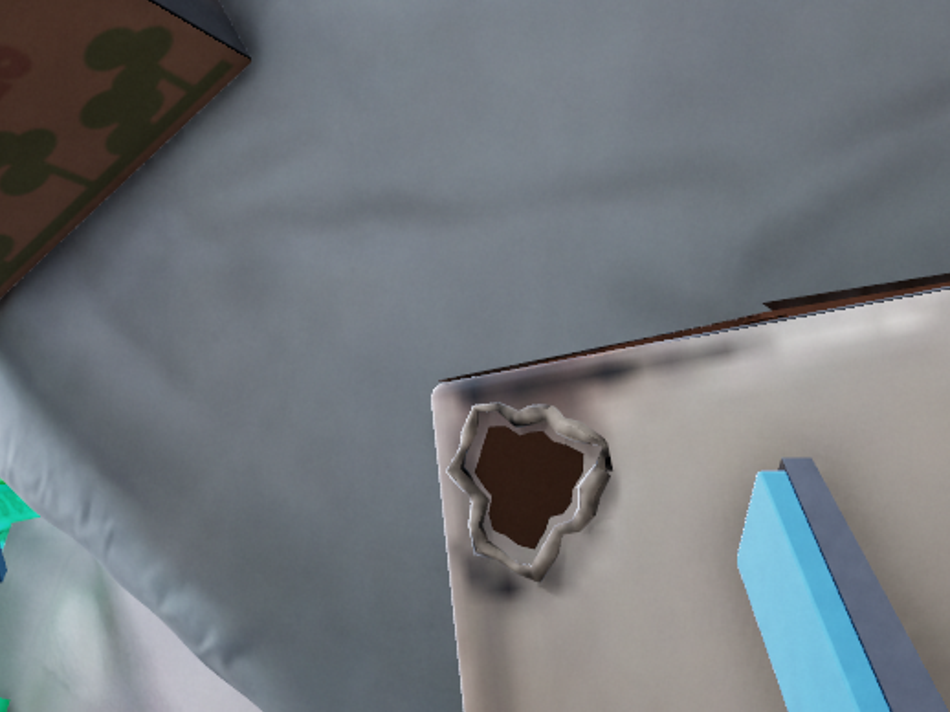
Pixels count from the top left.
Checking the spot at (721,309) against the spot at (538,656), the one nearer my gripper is the spot at (538,656).
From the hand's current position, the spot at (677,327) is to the right.
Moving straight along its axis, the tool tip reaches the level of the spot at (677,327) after 0.21 m.
